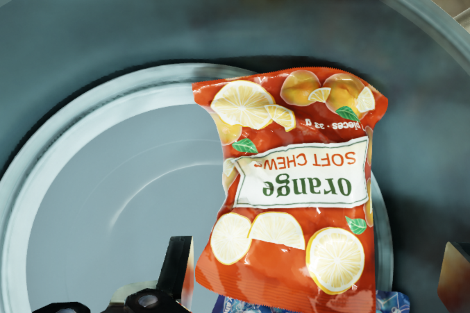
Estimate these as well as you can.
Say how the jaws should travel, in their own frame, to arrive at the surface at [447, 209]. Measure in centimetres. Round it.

8 to the right, then 1 down, then 6 forward

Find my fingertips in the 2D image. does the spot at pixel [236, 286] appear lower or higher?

lower

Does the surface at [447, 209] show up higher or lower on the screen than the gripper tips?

higher

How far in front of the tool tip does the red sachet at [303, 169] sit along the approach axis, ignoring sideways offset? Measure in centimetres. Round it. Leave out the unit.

7

